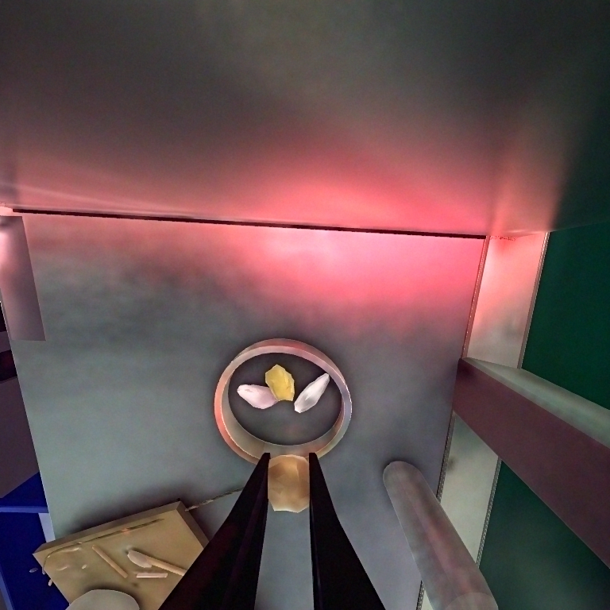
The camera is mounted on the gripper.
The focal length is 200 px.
Question: Find the depth of the pale faceted chunk at (265, 398).
Answer: 13.3 cm

Question: What depth would a depth sensor at the camera report for the spot at (128, 522)?
Answer: 14.6 cm

Question: I'm wondering how far the pale faceted chunk at (265, 398) is from the round ring at (229, 424).
Answer: 3.0 cm

Question: How far does the round ring at (229, 424) lie from the point of view of this shot?
Answer: 13.3 cm

Question: Find the distance between the spot at (5, 571) and the camera.
Answer: 47.0 cm

Question: How far do you reckon the spot at (343, 524) is from the spot at (129, 372)?
Answer: 19.5 cm

Question: What's the camera depth reading for the spot at (93, 225)?
Answer: 12.2 cm

Question: From the camera's point of view, which is nearer: the spot at (343, 524) or the spot at (235, 247)?
Answer: the spot at (235, 247)

